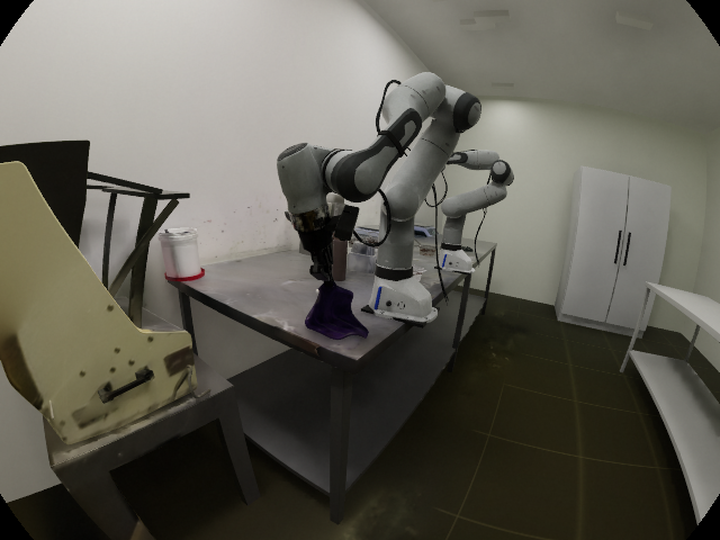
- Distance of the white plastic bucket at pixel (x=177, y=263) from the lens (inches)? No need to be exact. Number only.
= 39
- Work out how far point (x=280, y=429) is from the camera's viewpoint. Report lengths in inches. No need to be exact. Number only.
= 45
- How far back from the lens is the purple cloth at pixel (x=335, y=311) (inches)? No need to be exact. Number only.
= 30
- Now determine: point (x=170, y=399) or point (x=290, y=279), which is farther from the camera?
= point (x=290, y=279)
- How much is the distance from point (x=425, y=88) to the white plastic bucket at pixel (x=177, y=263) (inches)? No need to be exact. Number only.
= 41
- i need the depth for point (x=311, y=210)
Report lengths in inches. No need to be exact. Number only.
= 23
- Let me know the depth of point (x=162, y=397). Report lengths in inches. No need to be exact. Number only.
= 24
